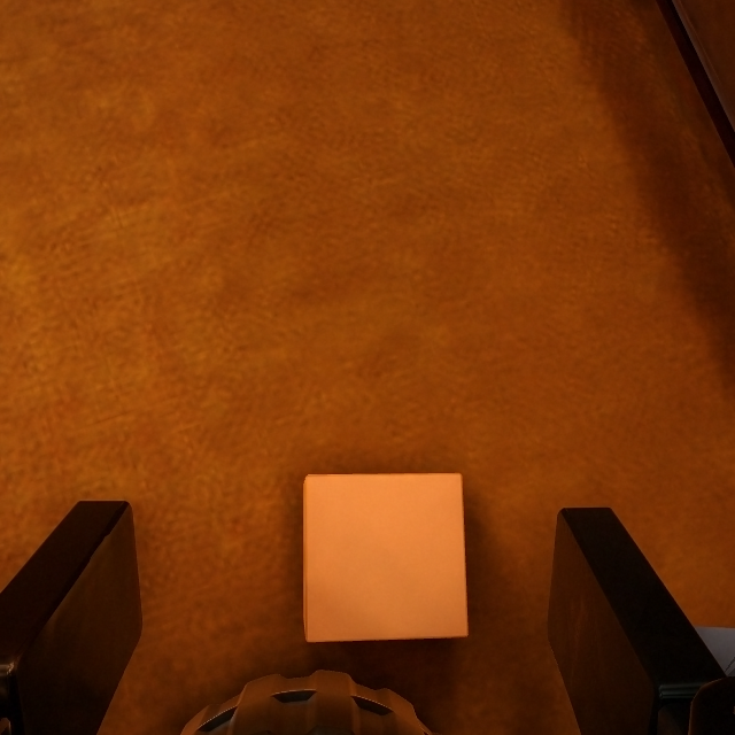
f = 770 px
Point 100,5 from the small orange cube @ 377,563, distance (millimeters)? Approximately 129 millimeters.
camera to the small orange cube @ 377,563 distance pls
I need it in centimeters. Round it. Approximately 12 centimeters.
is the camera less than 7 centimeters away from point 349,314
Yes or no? No.
